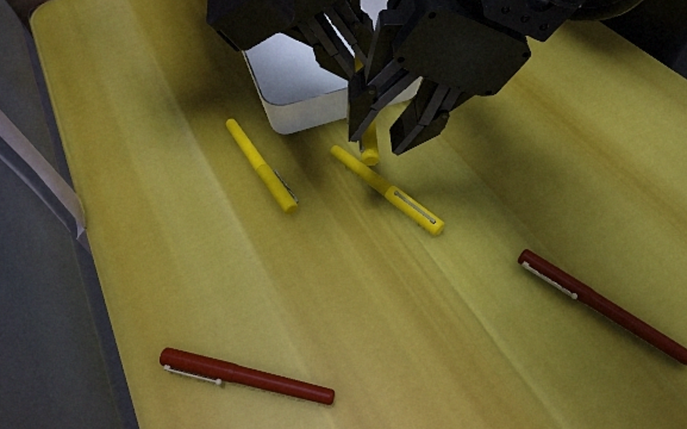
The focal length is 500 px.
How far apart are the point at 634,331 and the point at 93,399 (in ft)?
1.326

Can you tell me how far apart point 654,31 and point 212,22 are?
0.565 metres

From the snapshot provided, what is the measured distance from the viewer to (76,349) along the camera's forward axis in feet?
1.182

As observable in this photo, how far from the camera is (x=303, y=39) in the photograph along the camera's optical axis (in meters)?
0.434

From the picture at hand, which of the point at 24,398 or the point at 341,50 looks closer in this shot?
the point at 24,398

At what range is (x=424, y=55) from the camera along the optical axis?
0.998 feet

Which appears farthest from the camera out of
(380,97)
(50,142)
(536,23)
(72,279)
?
(50,142)

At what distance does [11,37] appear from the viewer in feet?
1.967

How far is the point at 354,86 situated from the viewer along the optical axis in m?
0.359

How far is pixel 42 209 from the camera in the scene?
1.397 feet

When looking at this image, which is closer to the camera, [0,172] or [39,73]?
[0,172]

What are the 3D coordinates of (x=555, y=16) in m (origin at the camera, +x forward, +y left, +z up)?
(0.260, -0.110, 0.103)

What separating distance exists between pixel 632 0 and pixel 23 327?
0.386 metres

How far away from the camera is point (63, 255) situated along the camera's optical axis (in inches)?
16.66

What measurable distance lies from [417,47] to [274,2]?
0.088 m

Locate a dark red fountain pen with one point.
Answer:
(257, 379)

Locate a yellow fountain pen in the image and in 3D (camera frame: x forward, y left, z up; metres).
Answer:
[253,157], at (0.500, 0.092, 0.057)

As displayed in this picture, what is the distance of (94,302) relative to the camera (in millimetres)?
448

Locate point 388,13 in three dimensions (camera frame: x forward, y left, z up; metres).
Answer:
(0.312, -0.028, 0.126)
